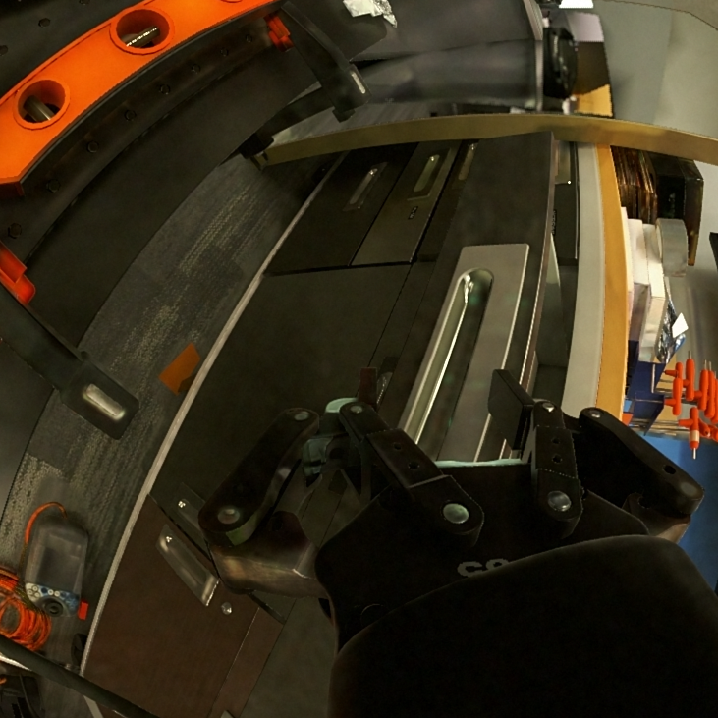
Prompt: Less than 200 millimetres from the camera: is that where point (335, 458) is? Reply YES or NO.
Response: YES

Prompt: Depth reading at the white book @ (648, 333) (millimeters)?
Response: 507 millimetres

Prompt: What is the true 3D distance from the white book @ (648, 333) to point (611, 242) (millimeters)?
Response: 220 millimetres

